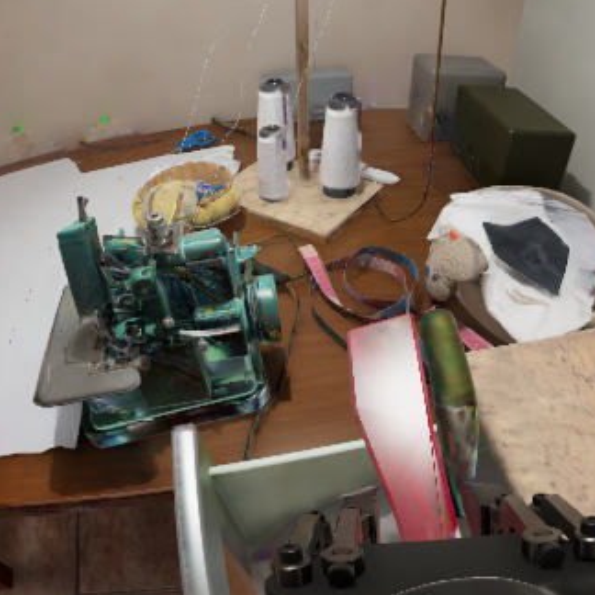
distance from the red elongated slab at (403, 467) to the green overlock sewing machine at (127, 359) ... 30.3 centimeters
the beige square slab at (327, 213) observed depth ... 74.2 centimeters
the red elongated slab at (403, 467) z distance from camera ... 21.4 centimeters
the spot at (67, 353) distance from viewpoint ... 44.2 centimeters
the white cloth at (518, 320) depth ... 46.1 centimeters
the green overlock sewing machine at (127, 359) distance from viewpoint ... 43.1 centimeters
